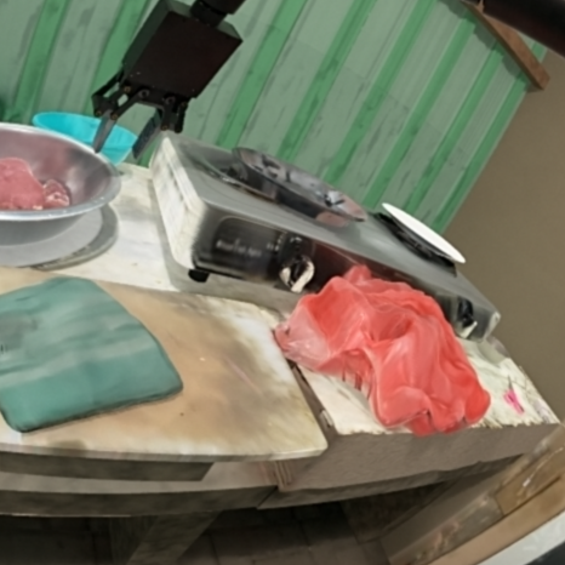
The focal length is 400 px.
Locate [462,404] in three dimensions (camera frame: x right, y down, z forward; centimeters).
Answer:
(23.8, 14.8, 47.1)

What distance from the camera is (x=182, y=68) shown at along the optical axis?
38.8cm

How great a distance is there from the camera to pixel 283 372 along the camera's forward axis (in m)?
0.42

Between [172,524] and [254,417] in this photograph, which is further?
[172,524]

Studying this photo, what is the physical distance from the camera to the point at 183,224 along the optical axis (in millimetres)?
437

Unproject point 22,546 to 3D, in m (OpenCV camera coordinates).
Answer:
(-0.586, 0.596, 0.637)

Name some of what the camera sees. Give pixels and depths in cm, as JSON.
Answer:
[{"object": "green cloth towel", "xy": [23, 349], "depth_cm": 25.6}, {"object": "stove burner pan support", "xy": [262, 175], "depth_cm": 53.2}, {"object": "cutting board", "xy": [249, 403], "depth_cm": 35.3}, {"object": "white plate", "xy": [440, 245], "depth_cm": 88.9}, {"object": "red plastic bag", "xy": [365, 347], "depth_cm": 41.7}]

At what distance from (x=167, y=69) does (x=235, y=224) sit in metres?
0.19

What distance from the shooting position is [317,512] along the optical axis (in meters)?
1.17

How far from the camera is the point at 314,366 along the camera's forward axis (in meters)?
0.47

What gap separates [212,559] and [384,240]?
0.89 meters

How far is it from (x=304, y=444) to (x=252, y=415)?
0.06 metres

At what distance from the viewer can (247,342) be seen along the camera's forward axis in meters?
0.43

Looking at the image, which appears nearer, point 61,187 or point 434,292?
point 61,187

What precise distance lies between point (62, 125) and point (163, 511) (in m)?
0.71

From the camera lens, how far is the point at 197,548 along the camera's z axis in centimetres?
87.4

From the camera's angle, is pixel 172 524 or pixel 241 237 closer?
pixel 241 237

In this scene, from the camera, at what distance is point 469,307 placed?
70.0 centimetres
